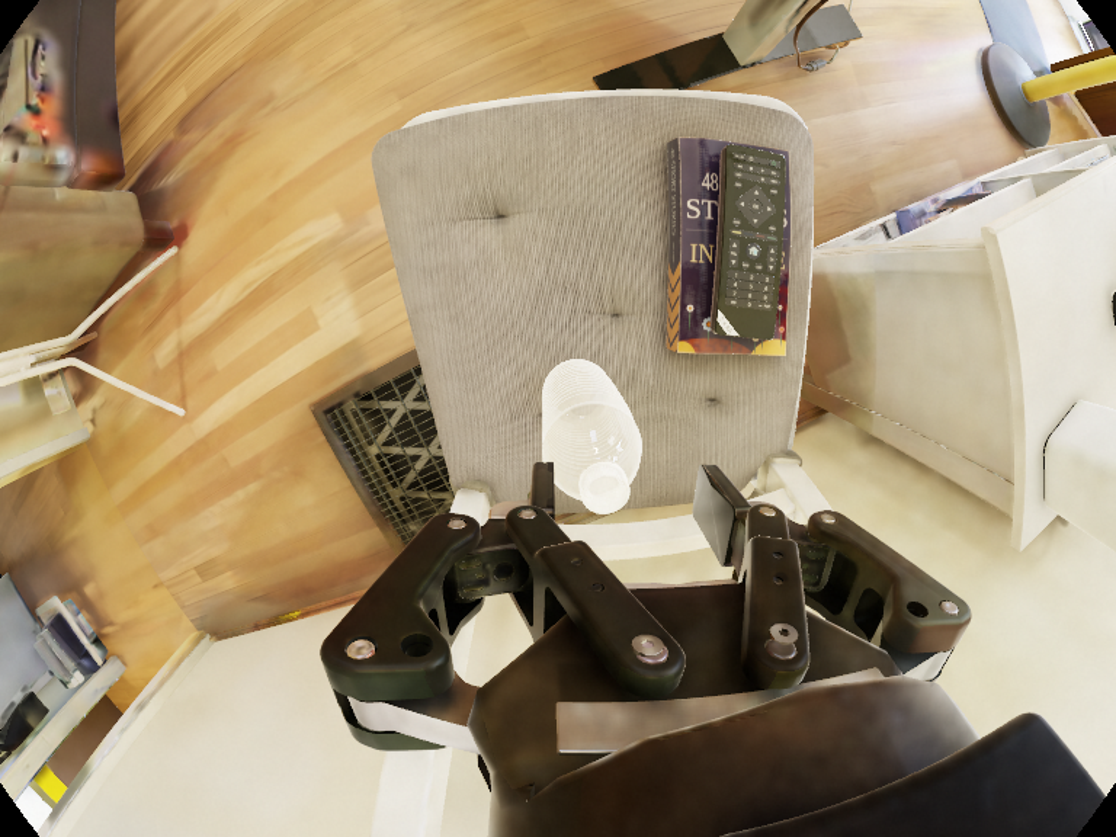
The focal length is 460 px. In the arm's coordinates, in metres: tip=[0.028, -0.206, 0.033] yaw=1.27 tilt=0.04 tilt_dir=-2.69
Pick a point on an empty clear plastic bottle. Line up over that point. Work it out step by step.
Empty clear plastic bottle: at (596, 417)
Where the gripper would land: (601, 414)
Gap right in the image: about -0.004 m
Gap up in the image: about -0.001 m
Image right, in the arm's axes = (cos(yaw), sin(yaw)) = (cos(1.27), sin(1.27)) = (0.296, 0.955)
Image up, in the arm's axes = (-sin(yaw), cos(yaw)) = (-0.955, 0.296)
Move = gap right * image right + gap up * image up = -0.004 * (0.296, 0.955) + (-0.001) * (-0.955, 0.296) = (0.000, -0.004) m
New position = tip + move = (0.028, -0.206) + (0.000, -0.004) = (0.028, -0.210) m
Length of the move = sqrt(0.000^2 + (-0.004)^2) = 0.004 m
Lined up already (within 0.02 m)? 0.004 < 0.02, so yes
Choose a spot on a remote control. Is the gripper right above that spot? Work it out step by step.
Remote control: at (740, 230)
Where the gripper would land: (601, 414)
Gap right in the image: about 0.115 m
Gap up in the image: about 0.131 m
Image right, in the arm's axes = (cos(yaw), sin(yaw)) = (cos(1.27), sin(1.27)) = (0.296, 0.955)
Image up, in the arm's axes = (-sin(yaw), cos(yaw)) = (-0.955, 0.296)
Move = gap right * image right + gap up * image up = 0.115 * (0.296, 0.955) + 0.131 * (-0.955, 0.296) = (-0.091, 0.149) m
New position = tip + move = (0.028, -0.206) + (-0.091, 0.149) = (-0.063, -0.057) m
Length of the move = sqrt((-0.091)^2 + 0.149^2) = 0.175 m
Lined up (within 0.02 m)? 0.175 >= 0.02, so no
